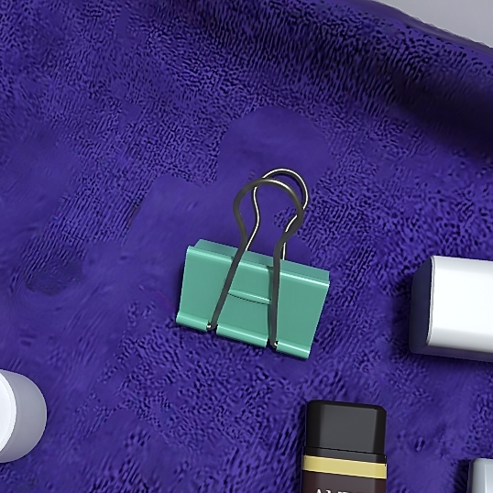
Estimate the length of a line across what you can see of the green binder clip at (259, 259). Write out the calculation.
True size ≈ 5.8 cm
Endpoints: (238, 340), (285, 167)
Size in the image = √((285 - 238)² + (340 - 167)²) = 179 px
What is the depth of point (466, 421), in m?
0.19
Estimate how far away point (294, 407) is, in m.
0.20
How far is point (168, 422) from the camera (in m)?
0.20
